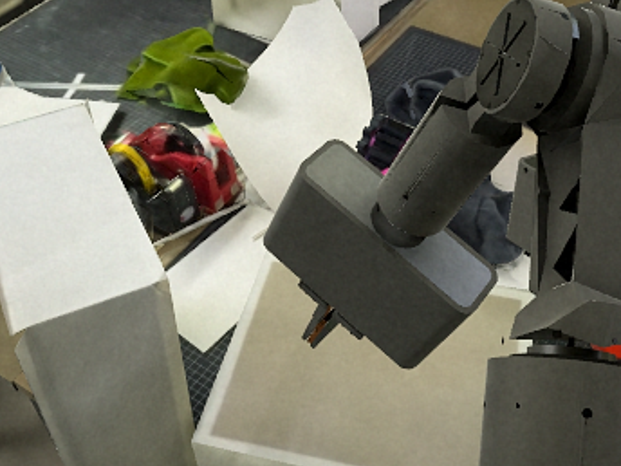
<question>Is the point at (x=472, y=255) nearer the camera than the point at (x=141, y=89) is?</question>
<answer>Yes</answer>
<question>Depth order question: does the large white cardboard box at (x=35, y=199) come after the point at (x=313, y=139) going away from the camera?</question>
<answer>No</answer>
<question>Compared with the point at (x=399, y=241), is the point at (x=197, y=279) closer to the camera?</question>
<answer>No</answer>
<question>Which has the lower depth value, the point at (x=475, y=49) or the point at (x=107, y=347)? Tell me briefly.</question>
<answer>It looks like the point at (x=107, y=347) is nearer.</answer>
